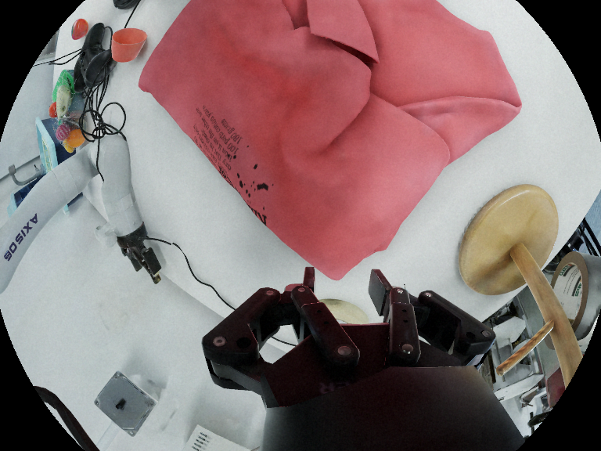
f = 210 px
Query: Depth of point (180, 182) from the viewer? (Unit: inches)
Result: 11.7
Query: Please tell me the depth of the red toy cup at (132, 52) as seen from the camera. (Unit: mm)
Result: 173
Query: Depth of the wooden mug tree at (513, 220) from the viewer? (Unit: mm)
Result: 155
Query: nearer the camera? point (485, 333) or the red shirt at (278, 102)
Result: point (485, 333)
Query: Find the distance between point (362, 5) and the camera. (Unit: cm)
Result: 11.0
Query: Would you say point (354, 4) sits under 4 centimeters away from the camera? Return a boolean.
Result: false
